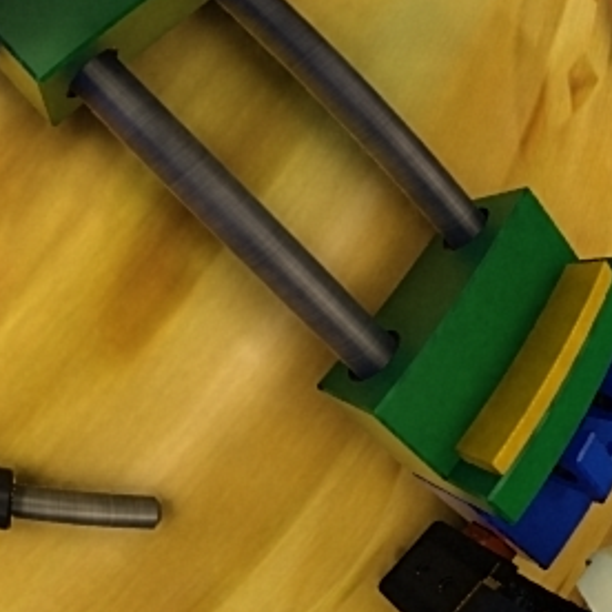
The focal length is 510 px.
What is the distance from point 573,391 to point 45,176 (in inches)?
6.00

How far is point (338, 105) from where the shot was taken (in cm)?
13.1

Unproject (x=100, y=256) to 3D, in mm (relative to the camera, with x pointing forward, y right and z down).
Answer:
(129, -55, -12)

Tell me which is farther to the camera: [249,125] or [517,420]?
[249,125]

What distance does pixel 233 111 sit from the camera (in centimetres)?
14.0

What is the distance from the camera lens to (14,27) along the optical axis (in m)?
0.08

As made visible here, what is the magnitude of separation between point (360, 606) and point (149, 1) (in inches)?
8.04

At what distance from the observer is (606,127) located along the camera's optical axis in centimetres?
20.9

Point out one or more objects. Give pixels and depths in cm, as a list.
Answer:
- rod (123, 100): 10.6 cm

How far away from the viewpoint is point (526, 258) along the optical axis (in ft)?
0.45

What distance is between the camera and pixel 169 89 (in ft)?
0.43

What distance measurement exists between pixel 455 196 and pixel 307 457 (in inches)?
3.50

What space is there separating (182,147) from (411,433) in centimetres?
9.0

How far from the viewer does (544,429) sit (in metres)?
0.12

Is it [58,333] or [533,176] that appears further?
[533,176]

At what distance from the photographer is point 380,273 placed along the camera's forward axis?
16.2cm

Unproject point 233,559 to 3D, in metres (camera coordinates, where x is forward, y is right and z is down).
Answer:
(0.151, -0.018, 0.082)
